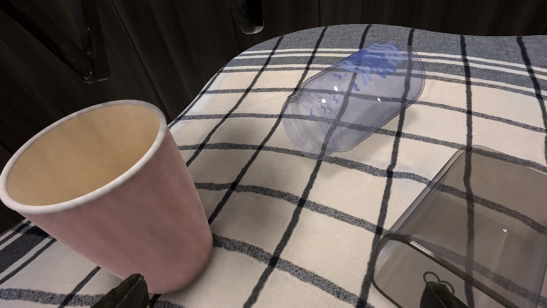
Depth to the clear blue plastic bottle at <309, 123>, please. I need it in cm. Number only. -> 27.3
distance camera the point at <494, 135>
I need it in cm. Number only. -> 24.7
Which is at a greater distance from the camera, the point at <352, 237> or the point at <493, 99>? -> point at <493, 99>
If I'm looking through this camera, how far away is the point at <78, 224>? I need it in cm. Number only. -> 11.4
